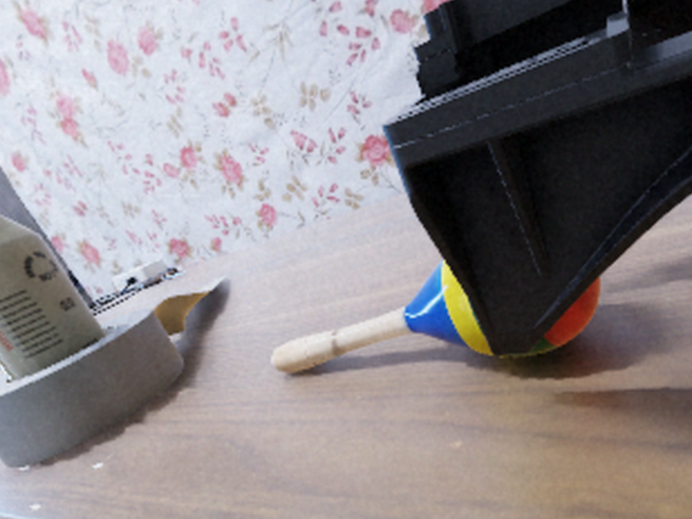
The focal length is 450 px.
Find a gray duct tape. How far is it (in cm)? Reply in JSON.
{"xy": [12, 426], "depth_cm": 28.0}
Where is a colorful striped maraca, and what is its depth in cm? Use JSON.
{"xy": [451, 309], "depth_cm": 17.4}
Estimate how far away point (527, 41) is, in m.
0.114
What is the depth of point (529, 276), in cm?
13.0
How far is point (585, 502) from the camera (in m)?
0.115
